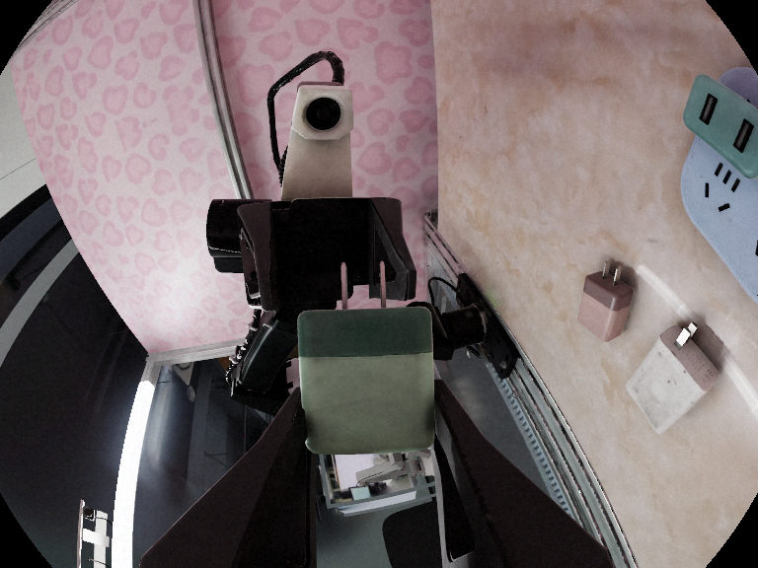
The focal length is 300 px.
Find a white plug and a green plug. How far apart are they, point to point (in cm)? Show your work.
White plug: at (659, 397), depth ≈ 12.8 cm
Green plug: at (382, 404), depth ≈ 8.1 cm
Offset across the image ≈ 19.5 cm
Depth offset = 12.8 − 8.1 = 4.7 cm
Distance = √(offset across the image² + depth offset²) = √(19.5² + 4.7²) = 20.1 cm
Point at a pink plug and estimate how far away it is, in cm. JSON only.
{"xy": [602, 293], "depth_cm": 18.7}
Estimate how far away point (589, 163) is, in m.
0.19
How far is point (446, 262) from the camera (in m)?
0.62
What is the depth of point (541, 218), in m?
0.28
